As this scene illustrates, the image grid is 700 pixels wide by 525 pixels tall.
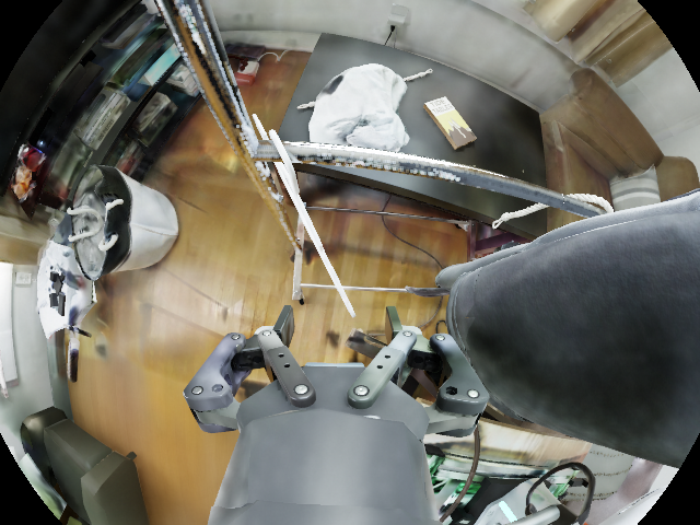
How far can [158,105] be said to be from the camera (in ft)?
2.902

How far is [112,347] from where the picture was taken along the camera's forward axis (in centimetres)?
94.0

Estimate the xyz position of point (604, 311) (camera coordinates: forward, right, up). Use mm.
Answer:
(77, 109, -21)

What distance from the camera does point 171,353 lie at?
986 mm

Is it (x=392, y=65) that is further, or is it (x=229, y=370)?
(x=392, y=65)

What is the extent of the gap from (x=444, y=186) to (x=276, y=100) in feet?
3.185

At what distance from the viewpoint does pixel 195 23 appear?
0.076m

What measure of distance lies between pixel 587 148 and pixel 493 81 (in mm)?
639

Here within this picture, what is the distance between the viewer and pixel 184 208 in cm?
104.4

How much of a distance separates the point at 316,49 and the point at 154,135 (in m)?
0.911

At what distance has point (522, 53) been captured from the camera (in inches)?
32.82

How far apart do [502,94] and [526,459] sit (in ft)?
3.740

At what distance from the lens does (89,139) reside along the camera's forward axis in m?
0.663

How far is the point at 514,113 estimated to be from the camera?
0.762 metres

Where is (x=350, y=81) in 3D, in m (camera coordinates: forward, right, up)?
(0.607, 0.001, 0.486)

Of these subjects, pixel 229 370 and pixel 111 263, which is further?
pixel 111 263

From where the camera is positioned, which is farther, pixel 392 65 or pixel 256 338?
pixel 392 65

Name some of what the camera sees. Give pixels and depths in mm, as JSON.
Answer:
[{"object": "white clothes hanger", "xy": [292, 178], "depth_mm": 249}, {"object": "book", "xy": [451, 127], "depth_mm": 697}, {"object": "basket", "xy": [129, 236], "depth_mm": 712}, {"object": "clothes rack", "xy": [195, 43], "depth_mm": 88}]
